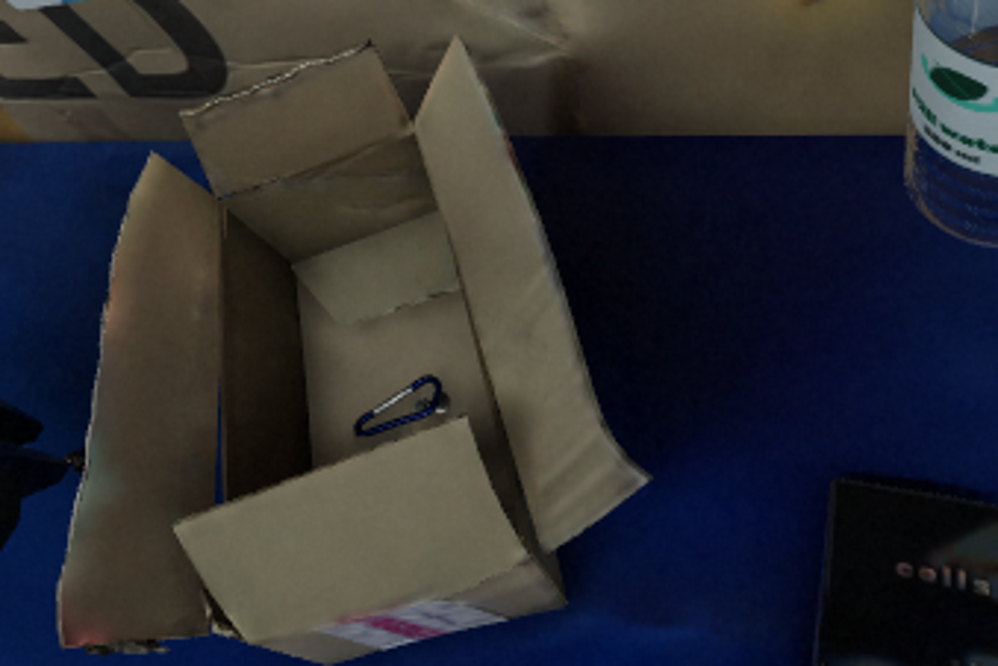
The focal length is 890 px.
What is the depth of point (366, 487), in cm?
28.4
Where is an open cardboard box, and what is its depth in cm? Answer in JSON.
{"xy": [437, 514], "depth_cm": 28.5}
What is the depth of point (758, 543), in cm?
31.3
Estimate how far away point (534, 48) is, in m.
0.40
